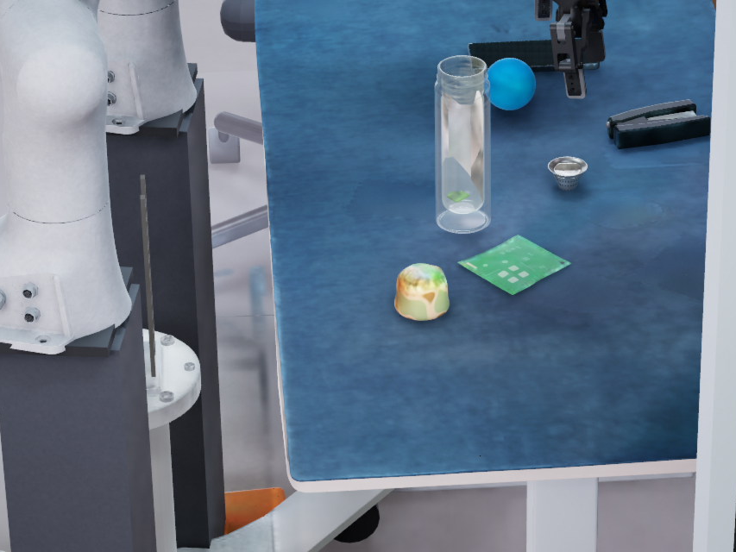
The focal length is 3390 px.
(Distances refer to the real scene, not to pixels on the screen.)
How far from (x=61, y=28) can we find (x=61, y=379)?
0.43 m

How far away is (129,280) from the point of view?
3793 millimetres

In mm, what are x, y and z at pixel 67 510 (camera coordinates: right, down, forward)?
(-336, 262, 3799)

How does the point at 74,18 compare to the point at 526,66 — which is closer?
the point at 74,18

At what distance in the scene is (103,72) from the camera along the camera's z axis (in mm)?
3488

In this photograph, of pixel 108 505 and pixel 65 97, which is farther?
pixel 108 505

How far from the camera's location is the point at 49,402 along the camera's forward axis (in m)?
3.73

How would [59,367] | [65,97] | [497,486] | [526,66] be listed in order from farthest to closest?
1. [497,486]
2. [526,66]
3. [59,367]
4. [65,97]

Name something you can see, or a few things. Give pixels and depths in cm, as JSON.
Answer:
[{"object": "blue ball", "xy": [512, 84], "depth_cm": 409.3}, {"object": "silver strainer", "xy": [561, 168], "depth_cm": 395.6}, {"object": "clear bottle", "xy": [462, 154], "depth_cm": 382.5}, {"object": "black stapler", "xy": [641, 120], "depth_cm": 405.7}]

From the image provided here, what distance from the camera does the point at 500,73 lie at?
161.32 inches

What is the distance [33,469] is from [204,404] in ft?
1.91

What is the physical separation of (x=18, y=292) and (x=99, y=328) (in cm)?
9.7

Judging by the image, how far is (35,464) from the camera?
377.1 centimetres

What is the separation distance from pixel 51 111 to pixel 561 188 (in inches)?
28.92

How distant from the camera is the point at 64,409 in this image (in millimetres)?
3729

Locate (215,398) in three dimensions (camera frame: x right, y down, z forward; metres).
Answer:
(-0.199, 0.159, 4.430)

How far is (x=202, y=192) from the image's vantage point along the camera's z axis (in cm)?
425.2

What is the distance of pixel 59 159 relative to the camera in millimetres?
3581
